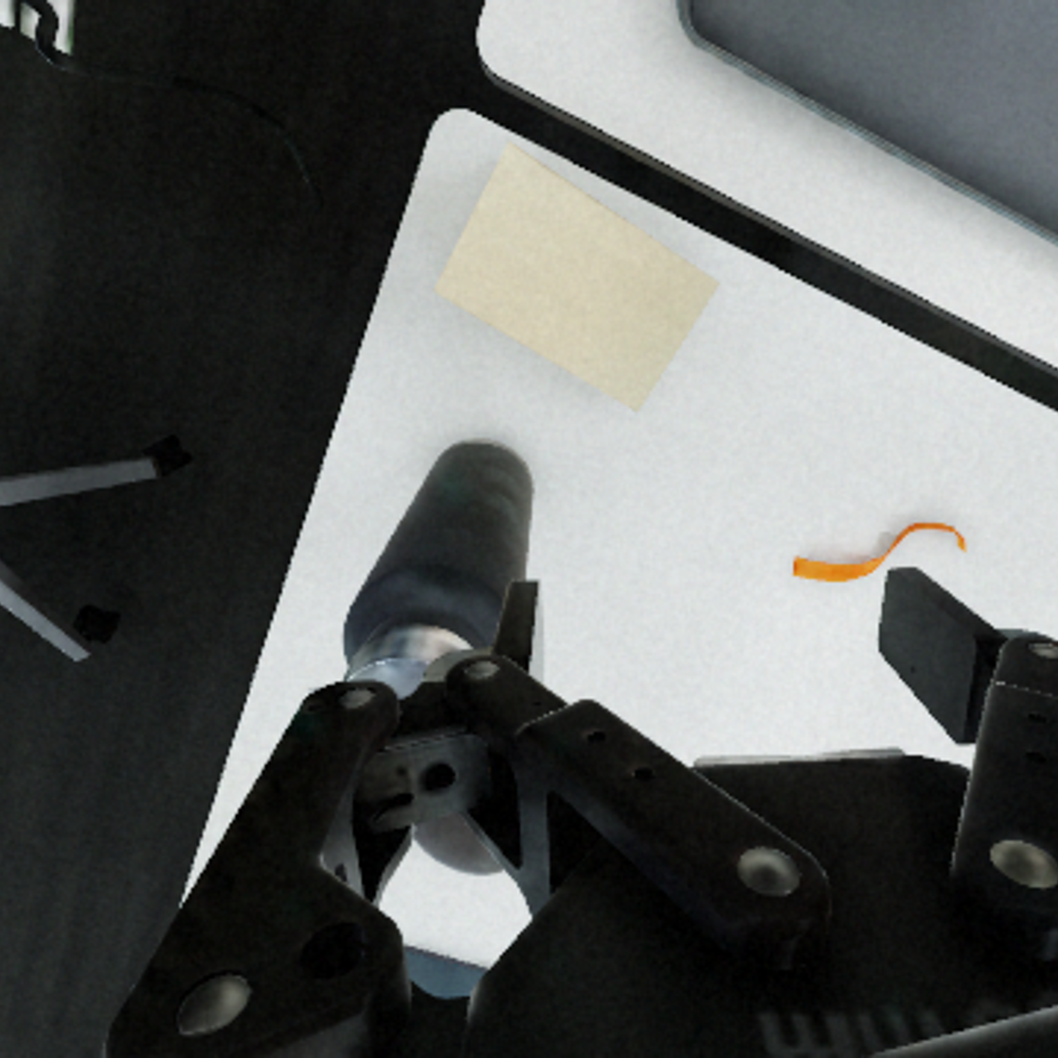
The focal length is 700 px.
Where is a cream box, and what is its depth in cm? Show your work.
Position in the image: (621, 283)
Opposite edges: (470, 215), (678, 347)
Size in the image = √((678 - 470)² + (347 - 215)²) = 246 px
True size ≈ 13.4 cm
Depth = focal length × true size / size in the image = 700 × 13.4 / 246 = 38.1 cm
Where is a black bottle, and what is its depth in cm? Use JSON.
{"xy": [451, 568], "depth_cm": 27.7}
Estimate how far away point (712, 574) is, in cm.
52.7
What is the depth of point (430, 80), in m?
1.032
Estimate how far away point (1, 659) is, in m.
1.314
